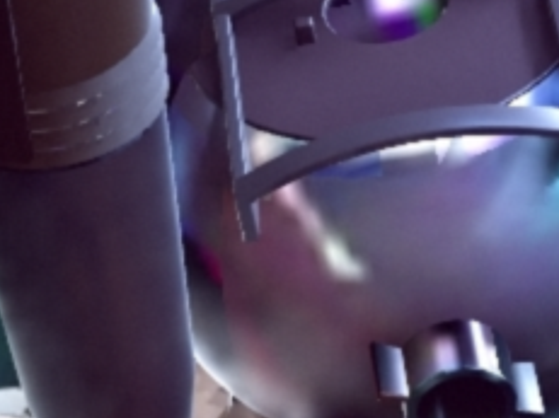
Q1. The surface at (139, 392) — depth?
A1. The surface at (139, 392) sits about 423 millimetres away.

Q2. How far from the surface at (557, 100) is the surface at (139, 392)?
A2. Close to 107 millimetres.

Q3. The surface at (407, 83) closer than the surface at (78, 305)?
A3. No

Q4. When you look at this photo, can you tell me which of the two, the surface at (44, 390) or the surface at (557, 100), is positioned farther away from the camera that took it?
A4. The surface at (557, 100), I'd say.

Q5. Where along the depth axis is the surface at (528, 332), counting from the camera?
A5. Its depth is about 498 millimetres.

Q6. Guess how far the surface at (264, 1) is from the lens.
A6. Its depth is about 515 millimetres.

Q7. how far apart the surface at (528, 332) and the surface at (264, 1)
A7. Somewhere around 74 millimetres.

